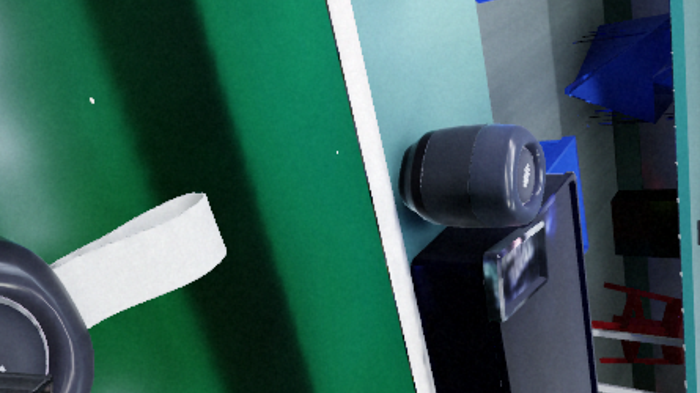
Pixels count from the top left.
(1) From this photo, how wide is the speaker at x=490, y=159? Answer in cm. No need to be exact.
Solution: Width-wise, the speaker at x=490, y=159 comes in at 16 centimetres.
